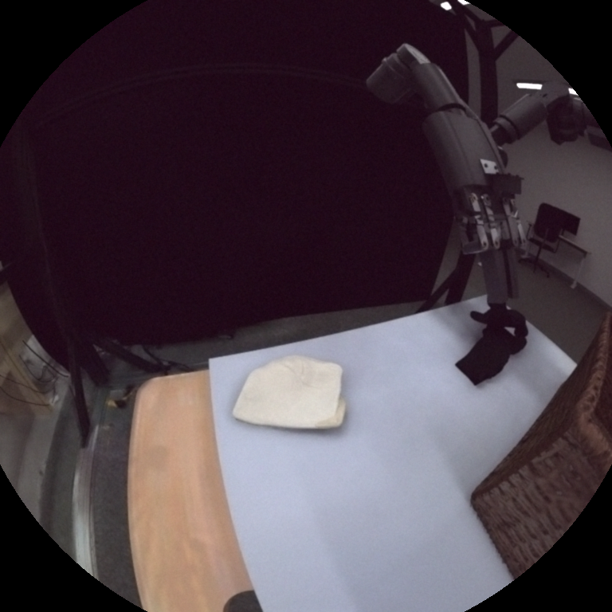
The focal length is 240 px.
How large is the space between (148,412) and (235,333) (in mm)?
1053

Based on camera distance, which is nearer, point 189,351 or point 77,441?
point 77,441

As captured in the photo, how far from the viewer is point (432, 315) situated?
31.3 centimetres

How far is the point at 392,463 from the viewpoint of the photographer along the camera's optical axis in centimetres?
14.3

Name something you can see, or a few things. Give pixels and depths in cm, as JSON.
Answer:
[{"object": "cream sock", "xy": [280, 386], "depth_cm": 19.0}, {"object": "black sock", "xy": [501, 313], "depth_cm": 21.0}]

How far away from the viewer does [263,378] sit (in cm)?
19.2

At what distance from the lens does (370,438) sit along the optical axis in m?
0.163

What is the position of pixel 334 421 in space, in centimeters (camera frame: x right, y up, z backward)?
(2.1, -8.6, -16.2)

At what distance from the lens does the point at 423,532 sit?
0.092 m

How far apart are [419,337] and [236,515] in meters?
0.267

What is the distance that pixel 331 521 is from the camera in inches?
4.24

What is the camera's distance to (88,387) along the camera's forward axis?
2.540 ft

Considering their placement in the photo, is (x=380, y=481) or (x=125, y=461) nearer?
(x=380, y=481)

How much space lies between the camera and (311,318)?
1356 millimetres

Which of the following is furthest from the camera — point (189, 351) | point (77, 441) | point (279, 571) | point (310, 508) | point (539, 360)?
point (189, 351)

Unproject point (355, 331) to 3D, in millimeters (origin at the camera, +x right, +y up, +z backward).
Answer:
(59, -30, -279)

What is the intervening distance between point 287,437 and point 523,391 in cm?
27.2

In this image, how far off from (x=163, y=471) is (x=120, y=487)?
2.539 feet
